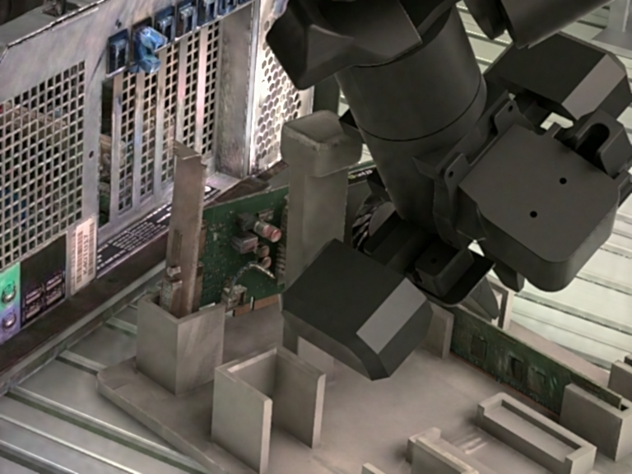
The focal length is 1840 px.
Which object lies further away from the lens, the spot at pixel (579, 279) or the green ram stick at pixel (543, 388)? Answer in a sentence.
Looking at the spot at pixel (579, 279) and the green ram stick at pixel (543, 388), the one further back is the spot at pixel (579, 279).
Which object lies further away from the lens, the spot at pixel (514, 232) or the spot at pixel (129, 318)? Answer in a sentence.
Looking at the spot at pixel (514, 232) and the spot at pixel (129, 318), the one further back is the spot at pixel (129, 318).
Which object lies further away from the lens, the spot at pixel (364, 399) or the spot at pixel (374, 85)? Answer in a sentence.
Looking at the spot at pixel (364, 399) and the spot at pixel (374, 85), the one further back is the spot at pixel (364, 399).
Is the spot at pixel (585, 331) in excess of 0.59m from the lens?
Yes.
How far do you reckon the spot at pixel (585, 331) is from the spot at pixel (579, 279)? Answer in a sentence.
A straight line from the spot at pixel (585, 331) to the spot at pixel (579, 279) would be 0.056m long.
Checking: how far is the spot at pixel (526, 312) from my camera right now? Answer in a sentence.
The camera is separated from the spot at pixel (526, 312) by 0.989m.
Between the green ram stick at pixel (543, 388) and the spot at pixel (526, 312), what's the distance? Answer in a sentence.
Going straight from the green ram stick at pixel (543, 388) to the spot at pixel (526, 312) covers 0.108m.
